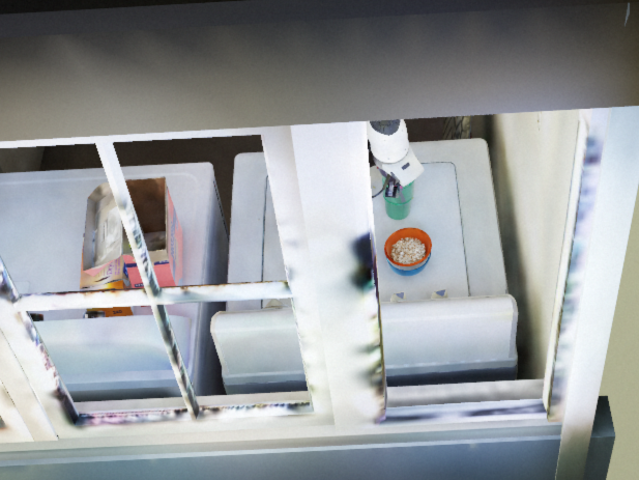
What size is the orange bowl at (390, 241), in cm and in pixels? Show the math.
Real size: about 11.5 cm
Opposite edges: (384, 246), (431, 246)
Apparent size = 431 - 384 = 47 px
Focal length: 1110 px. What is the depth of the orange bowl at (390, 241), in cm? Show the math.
Depth = focal length * real size / apparent size = 1110 * 11.5 / 47 = 271.6 cm
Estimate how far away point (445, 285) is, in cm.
271.2
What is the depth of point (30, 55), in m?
1.49
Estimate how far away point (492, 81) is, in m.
1.54
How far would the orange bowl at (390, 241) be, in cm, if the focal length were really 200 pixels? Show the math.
Depth = focal length * real size / apparent size = 200 * 11.5 / 47 = 48.9 cm
